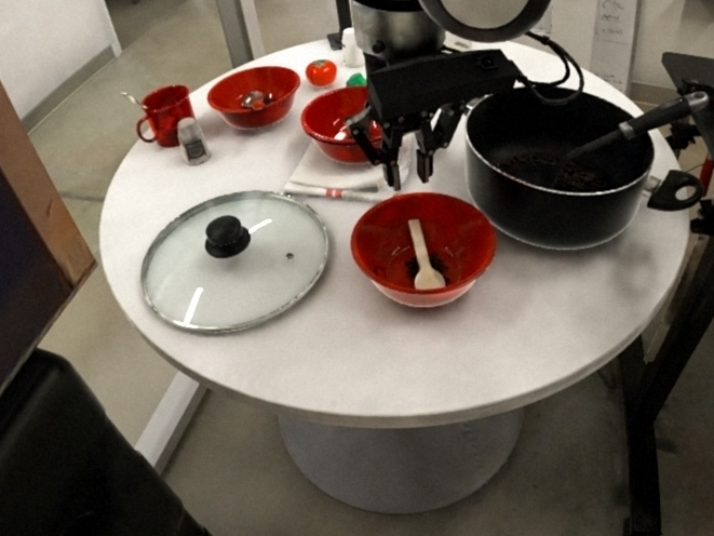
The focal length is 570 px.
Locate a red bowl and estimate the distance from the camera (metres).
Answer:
(447, 237), 0.690 metres

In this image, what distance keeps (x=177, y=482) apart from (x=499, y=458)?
75.7 centimetres

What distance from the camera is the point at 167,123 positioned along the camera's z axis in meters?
0.889

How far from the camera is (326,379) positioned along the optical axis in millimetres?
582

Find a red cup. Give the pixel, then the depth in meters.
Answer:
[163,130], 0.898 meters

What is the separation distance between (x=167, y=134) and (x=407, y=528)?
0.928 m

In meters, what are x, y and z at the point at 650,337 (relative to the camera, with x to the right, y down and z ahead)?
(0.807, 0.183, 1.426)

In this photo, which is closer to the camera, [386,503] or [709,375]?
[386,503]

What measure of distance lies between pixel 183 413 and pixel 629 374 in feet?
3.602

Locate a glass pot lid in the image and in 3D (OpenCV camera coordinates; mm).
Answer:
(238,242), at (-144, -31, 685)

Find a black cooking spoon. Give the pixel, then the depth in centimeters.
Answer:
(658, 117), 63.8 centimeters

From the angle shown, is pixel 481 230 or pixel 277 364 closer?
pixel 277 364

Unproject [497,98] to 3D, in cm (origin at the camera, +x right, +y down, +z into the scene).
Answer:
(19.6, -23.1, 75.3)

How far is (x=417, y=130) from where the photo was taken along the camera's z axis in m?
0.594

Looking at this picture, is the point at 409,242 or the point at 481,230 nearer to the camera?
the point at 481,230

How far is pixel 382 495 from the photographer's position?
1.191m

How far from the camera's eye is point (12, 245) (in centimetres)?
34.3

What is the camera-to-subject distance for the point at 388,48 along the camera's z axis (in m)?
0.491

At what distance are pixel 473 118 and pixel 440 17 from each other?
36.1 centimetres

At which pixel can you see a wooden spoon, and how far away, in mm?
(433, 277), 631 mm

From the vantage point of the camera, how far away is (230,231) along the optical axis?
670mm

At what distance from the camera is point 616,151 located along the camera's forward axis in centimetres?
74.8
